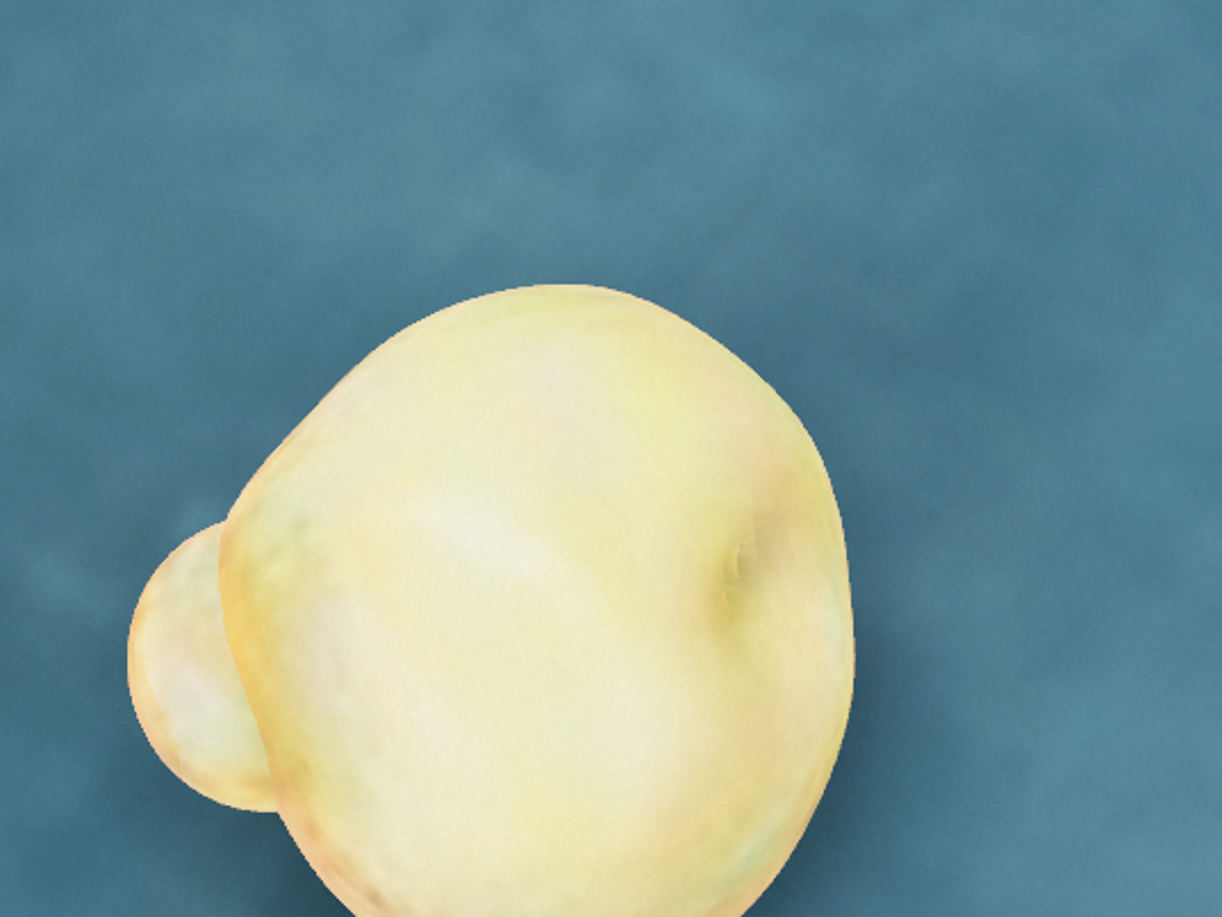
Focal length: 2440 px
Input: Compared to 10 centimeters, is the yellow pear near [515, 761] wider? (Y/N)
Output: N.
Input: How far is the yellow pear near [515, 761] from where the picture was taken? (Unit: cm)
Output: 23.9 centimeters.
